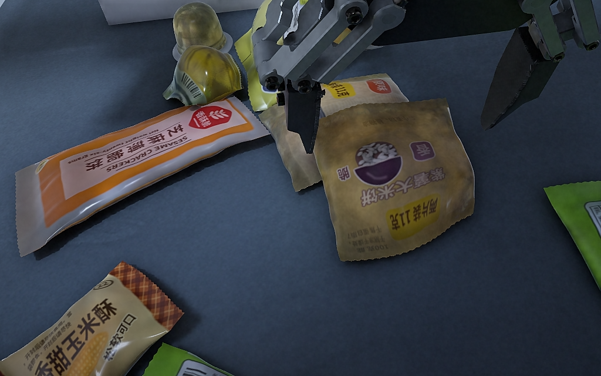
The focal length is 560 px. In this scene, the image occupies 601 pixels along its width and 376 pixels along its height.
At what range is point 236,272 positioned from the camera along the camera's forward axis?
0.964 feet

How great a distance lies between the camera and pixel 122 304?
0.868 ft

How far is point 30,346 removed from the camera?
10.19 inches

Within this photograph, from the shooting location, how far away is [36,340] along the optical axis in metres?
0.262

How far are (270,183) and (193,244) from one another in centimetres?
5.8

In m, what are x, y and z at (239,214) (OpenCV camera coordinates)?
(-0.035, 0.015, 0.320)

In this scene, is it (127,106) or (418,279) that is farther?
(127,106)

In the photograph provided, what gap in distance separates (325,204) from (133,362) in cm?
13.0

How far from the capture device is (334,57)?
200 mm

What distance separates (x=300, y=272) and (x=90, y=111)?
0.697 feet

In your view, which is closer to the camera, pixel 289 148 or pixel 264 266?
pixel 264 266

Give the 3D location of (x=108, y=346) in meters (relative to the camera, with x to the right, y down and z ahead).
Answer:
(-0.084, 0.069, 0.248)

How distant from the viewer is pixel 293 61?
0.646ft

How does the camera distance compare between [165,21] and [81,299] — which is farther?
[165,21]

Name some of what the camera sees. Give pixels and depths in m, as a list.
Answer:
- golden brown cracker pack (381,192): 0.293 m
- orange snack pack (42,200): 0.329 m
- olive yellow small bag (197,66): 0.365 m

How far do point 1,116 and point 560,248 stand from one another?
0.380 m

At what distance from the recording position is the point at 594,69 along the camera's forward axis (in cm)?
36.7

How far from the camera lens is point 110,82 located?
16.71 inches
